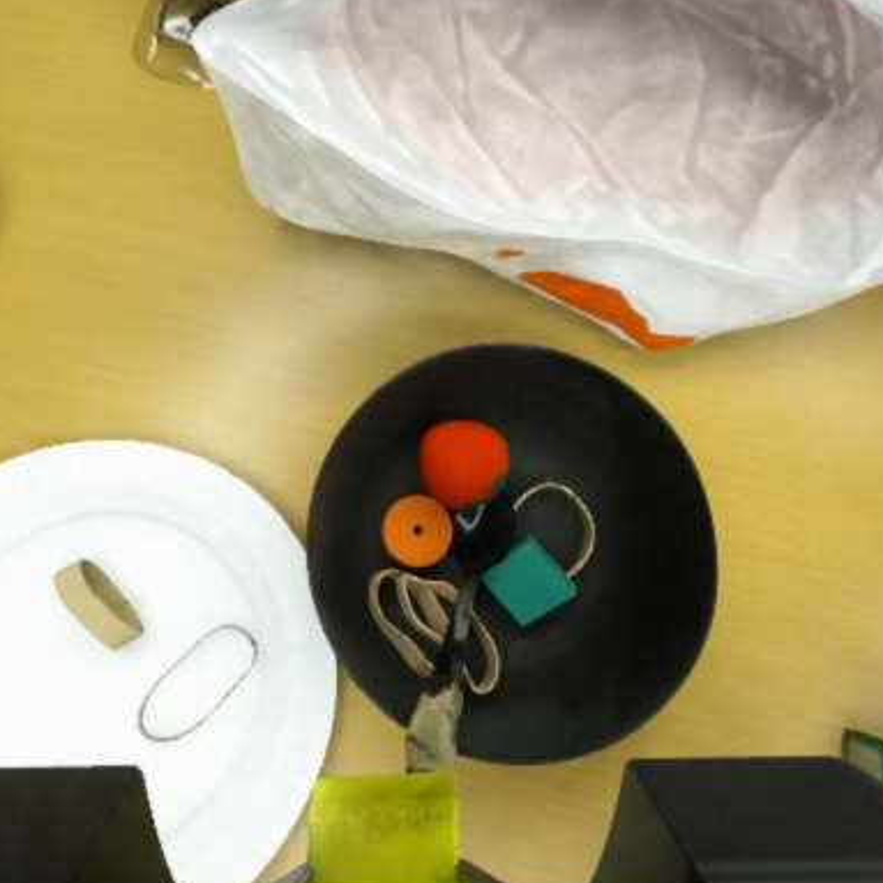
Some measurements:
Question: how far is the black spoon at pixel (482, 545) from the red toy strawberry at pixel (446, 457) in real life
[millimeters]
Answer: About 56 millimeters

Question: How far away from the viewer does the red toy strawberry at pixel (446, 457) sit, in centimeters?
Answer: About 27.0 centimeters

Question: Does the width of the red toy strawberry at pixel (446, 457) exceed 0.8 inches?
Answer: Yep

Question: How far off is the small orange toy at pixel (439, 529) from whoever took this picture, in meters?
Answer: About 0.296 meters

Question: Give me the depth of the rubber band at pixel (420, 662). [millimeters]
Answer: About 265 millimeters

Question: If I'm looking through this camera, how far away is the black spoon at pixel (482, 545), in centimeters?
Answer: About 29.7 centimeters

